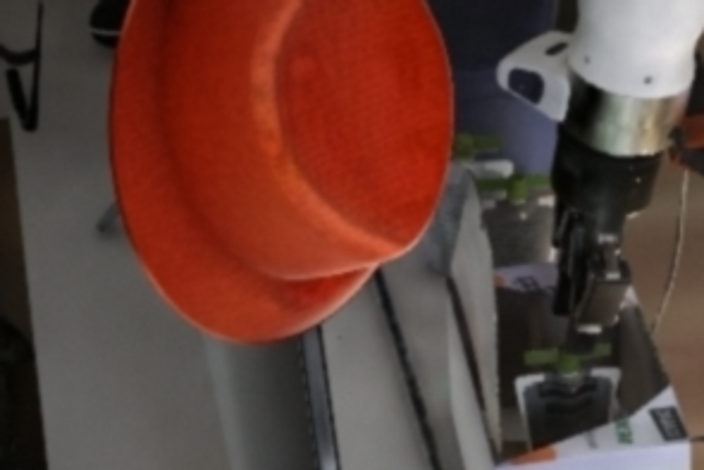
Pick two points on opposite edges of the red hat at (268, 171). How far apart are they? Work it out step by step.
Actual size ≈ 18.2 cm
Endpoints: (112, 171), (446, 171)
Apparent size = 446 - 112 = 334 px
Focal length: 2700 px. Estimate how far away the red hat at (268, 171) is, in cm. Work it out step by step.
Distance = focal length × actual size / apparent size = 2700 × 18.2 / 334 = 147.1 cm
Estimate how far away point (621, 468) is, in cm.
188.7
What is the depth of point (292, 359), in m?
1.616
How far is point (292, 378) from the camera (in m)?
1.629
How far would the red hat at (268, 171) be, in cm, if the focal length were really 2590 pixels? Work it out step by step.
Distance = focal length × actual size / apparent size = 2590 × 18.2 / 334 = 141.1 cm
